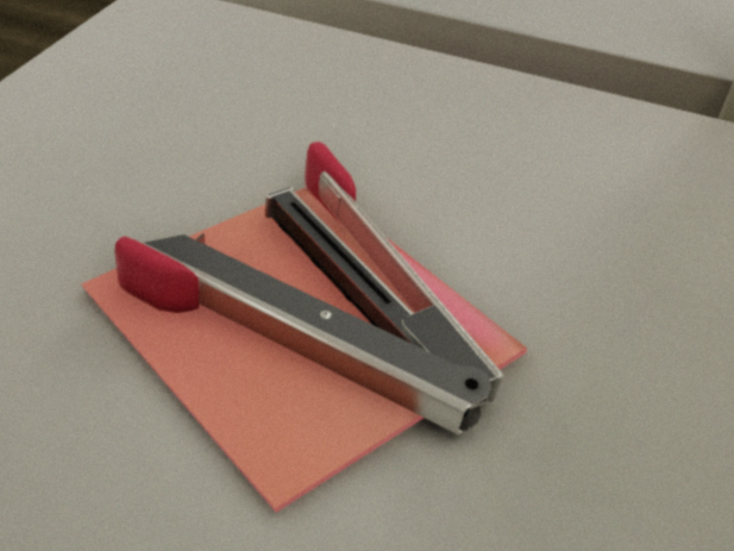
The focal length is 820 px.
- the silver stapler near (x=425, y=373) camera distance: 17.9 centimetres
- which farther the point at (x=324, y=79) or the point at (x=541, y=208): The point at (x=324, y=79)
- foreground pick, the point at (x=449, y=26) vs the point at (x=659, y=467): The point at (x=659, y=467)
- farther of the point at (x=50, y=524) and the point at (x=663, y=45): The point at (x=663, y=45)
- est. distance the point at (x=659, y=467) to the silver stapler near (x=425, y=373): 5.7 centimetres
